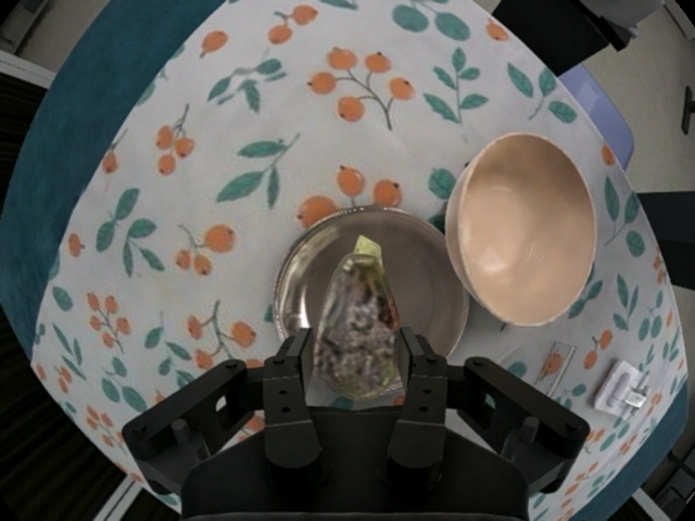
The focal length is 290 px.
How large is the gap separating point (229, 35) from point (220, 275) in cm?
21.0

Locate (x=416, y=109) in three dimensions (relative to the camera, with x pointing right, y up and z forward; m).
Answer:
(0.052, 0.115, 0.193)

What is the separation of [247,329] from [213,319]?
3.0 cm

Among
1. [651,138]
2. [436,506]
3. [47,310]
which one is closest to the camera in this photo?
[436,506]

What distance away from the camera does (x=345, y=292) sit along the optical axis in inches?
5.42

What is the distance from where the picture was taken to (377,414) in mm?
76

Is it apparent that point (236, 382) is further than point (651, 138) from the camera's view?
No

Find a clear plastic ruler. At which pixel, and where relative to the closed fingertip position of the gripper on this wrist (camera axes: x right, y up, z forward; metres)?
(551, 381), offset (0.201, -0.076, 0.074)

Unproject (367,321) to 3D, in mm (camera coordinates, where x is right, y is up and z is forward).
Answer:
(10, -30, 139)

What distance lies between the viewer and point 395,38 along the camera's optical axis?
18.5 cm

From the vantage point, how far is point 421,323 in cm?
21.4

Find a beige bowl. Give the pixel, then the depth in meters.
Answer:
(522, 189), 0.189 meters

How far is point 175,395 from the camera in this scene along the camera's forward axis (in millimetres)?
77

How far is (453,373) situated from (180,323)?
217 millimetres

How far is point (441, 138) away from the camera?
0.644 ft

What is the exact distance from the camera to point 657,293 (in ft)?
0.702

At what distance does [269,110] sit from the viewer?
0.635 feet

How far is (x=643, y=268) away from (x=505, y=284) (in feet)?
0.751

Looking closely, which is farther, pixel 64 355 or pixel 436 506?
pixel 64 355
